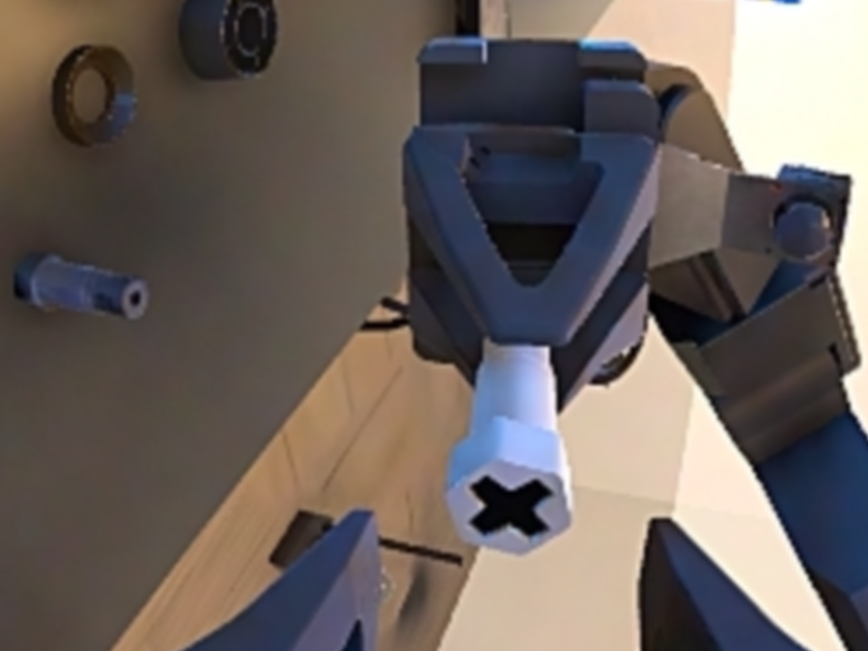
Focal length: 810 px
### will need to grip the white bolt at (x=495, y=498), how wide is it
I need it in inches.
about 0.7 in

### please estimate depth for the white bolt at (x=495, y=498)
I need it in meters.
about 0.123 m

